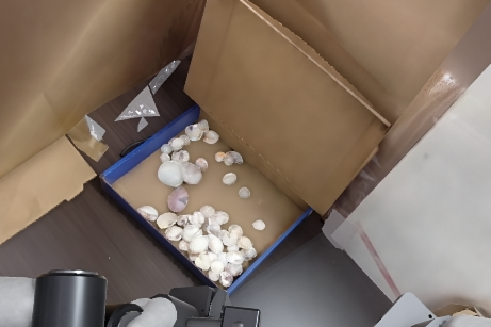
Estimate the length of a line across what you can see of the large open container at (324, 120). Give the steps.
Physical size ≈ 34.8 cm
Edge pixels: (158, 242), (307, 44)
Size in the image = √((307 − 158)² + (242 − 44)²) = 248 px
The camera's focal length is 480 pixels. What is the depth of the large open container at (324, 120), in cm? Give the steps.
Distance from the camera = focal length × physical size / size in the image = 480 × 34.8 / 248 = 67.4 cm
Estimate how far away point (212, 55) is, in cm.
71.3
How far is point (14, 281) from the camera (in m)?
0.44
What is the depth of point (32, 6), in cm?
45.3
